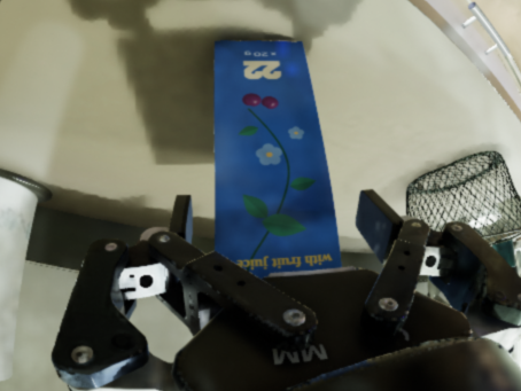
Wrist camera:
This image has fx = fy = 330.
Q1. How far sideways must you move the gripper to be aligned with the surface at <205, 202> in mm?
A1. 45 mm left

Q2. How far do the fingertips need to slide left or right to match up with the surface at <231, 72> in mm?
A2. 22 mm left

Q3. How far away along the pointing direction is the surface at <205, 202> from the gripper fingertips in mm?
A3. 283 mm

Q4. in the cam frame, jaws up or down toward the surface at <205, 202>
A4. Down

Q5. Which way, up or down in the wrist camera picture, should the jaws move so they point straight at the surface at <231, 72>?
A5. Up

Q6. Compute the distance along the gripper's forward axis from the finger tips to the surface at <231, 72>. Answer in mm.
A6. 35 mm

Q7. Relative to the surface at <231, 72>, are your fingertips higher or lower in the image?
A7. Lower

